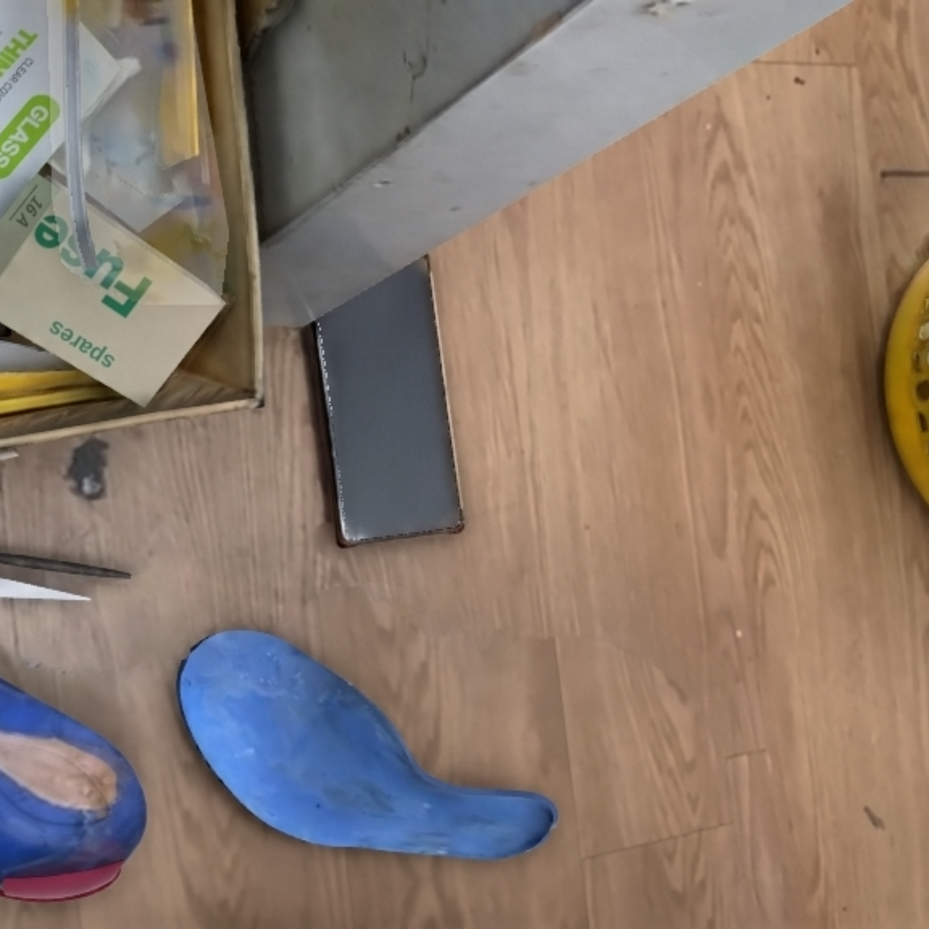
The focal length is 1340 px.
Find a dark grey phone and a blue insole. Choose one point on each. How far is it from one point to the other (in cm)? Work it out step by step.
Dark grey phone: at (405, 481), depth ≈ 78.7 cm
Blue insole: at (321, 749), depth ≈ 73.9 cm
Gap across the image ≈ 15.4 cm
Depth gap = 78.7 − 73.9 = 4.8 cm
Total distance = √(gap across the image² + depth gap²) = √(15.4² + 4.8²) = 16.1 cm
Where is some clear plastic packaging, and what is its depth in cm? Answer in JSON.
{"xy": [137, 149], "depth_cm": 49.4}
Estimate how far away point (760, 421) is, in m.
0.905
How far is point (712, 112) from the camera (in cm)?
91.0
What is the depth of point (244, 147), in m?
0.535
